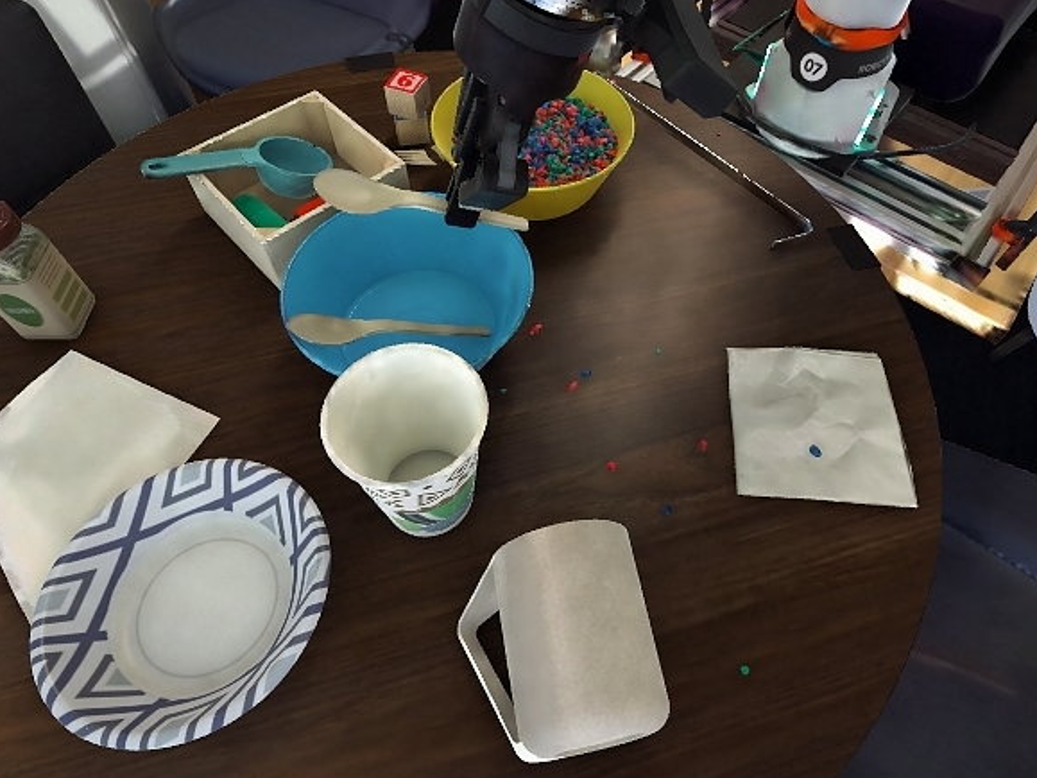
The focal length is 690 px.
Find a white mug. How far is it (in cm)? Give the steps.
Location: (556, 662)
Edge pixels: (530, 532), (584, 752)
Size in the image = √((584 − 530)² + (752 − 532)²) = 227 px
Physical size ≈ 11.6 cm
Distance = focal length × physical size ÷ size in the image = 690 × 11.6 ÷ 227 = 35.3 cm
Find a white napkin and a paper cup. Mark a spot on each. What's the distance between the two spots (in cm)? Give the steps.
White napkin: at (844, 409), depth ≈ 51.2 cm
Paper cup: at (405, 443), depth ≈ 46.4 cm
Offset in the image plane ≈ 31.3 cm
Depth offset = 51.2 − 46.4 = 4.8 cm
Total distance = √(offset in the image plane² + depth offset²) = √(31.3² + 4.8²) = 31.7 cm
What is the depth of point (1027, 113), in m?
0.96
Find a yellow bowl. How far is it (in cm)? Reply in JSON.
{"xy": [534, 199], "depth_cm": 56.6}
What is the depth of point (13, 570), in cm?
42.0
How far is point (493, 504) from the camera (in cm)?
46.5
